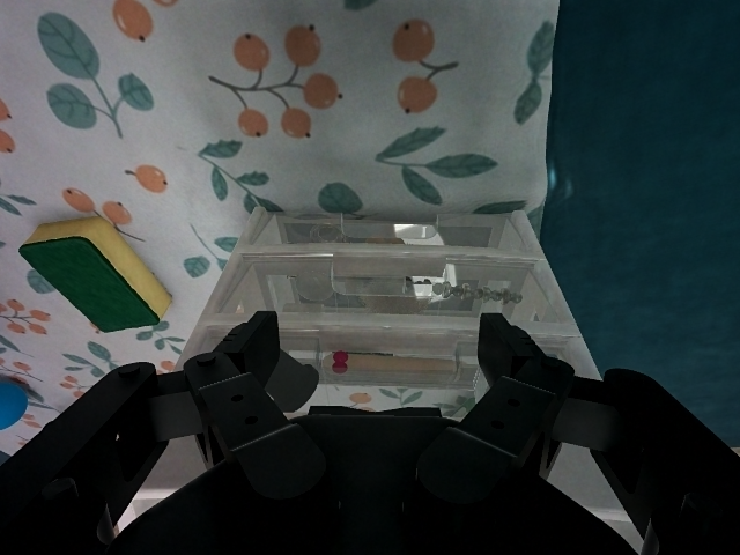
Prompt: For alignment with the point at (641, 112), how much vertical motion in the tool frame does the gripper need? Write numbers in words.
Response: Up by ninety-six millimetres.

Prompt: What depth would a depth sensor at the camera report for the point at (149, 303)? Write numbers in words.
Response: Three hundred fifty-six millimetres.

Prompt: Relative to my fingertips, how far to the side is the point at (149, 303)? Write numbers in words.
Response: Left by two hundred seventeen millimetres.

Prompt: Along the direction of approach, how far does the point at (641, 112) lie ahead of the tips? Write numbers in words.
Response: One hundred thirty millimetres.

Prompt: Looking down from my wrist, is the point at (641, 112) off to my left? Write 1 for yes and 0 for no.
Response: 0

Prompt: Lateral offset direction of the point at (695, 319) relative to the TCP: left or right?
Response: Right.

